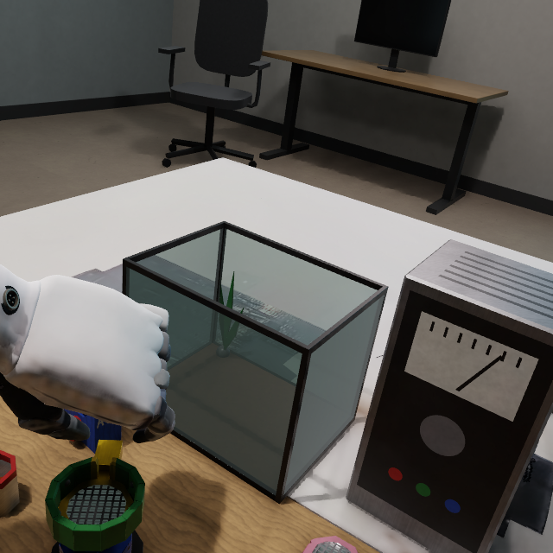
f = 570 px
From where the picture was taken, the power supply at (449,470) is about 43 cm away.
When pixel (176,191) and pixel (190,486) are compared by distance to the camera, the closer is pixel (190,486).
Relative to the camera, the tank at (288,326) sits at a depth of 60 cm.
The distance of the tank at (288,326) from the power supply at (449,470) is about 23 cm.
